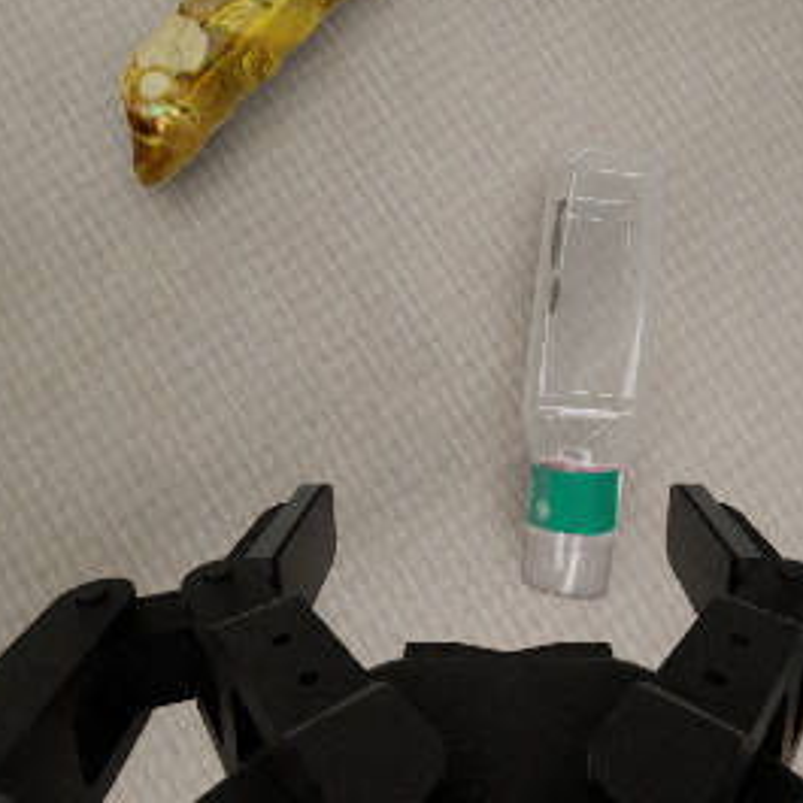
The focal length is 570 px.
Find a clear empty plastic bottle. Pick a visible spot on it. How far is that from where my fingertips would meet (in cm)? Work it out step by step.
Where the fingertips would meet: pixel (500, 508), depth ≈ 15.3 cm
Clear empty plastic bottle: pixel (619, 292), depth ≈ 25.9 cm
Forward = object depth − fingertip depth = 25.9 − 15.3 = 10.6 cm
Right of the fingertips ≈ 5.5 cm
Down from the fingertips ≈ -7.1 cm
Straight-line distance = √(forward² + right² + down²) = √(10.6² + 5.5² + (-7.1)²) = 13.9 cm
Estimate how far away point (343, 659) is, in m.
0.074
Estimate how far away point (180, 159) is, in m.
0.305
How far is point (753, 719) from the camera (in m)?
0.065
